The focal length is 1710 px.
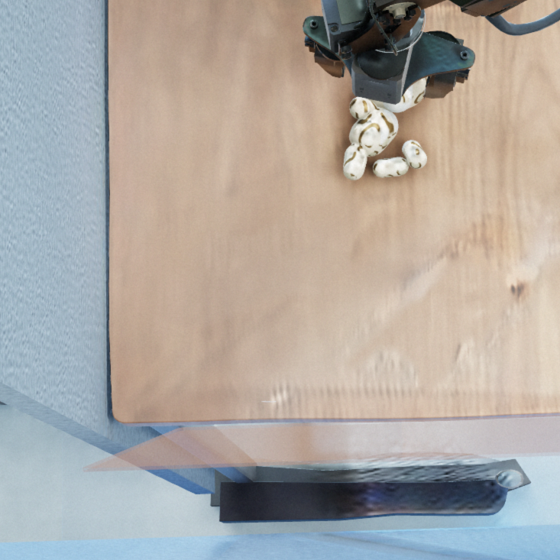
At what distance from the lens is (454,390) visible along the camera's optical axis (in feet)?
3.472

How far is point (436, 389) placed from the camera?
3.475 feet

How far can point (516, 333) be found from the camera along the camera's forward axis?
1.062 metres

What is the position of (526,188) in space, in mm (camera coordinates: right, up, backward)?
(156, 58, -1078)

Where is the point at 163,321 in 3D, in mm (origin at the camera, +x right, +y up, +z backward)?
(-74, -26, -1080)

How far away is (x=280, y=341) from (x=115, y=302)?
107mm

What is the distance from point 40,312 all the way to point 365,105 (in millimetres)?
280

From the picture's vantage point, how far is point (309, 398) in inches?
41.90

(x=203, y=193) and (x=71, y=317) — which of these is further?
(x=203, y=193)

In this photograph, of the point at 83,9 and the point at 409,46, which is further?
the point at 83,9

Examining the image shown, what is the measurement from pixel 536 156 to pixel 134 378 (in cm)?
29.0

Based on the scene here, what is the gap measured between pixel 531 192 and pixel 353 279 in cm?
12.5

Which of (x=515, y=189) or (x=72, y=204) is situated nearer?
(x=72, y=204)

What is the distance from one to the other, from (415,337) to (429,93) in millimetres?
151

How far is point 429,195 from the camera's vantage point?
3.549 feet

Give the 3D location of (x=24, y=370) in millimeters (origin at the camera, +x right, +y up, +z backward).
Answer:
(-126, -44, -847)

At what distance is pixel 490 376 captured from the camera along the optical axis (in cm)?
105.8

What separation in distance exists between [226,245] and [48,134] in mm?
191

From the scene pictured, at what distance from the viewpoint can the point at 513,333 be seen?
3.484 feet

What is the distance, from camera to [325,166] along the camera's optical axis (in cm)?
109.0

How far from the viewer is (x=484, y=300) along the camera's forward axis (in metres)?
1.067
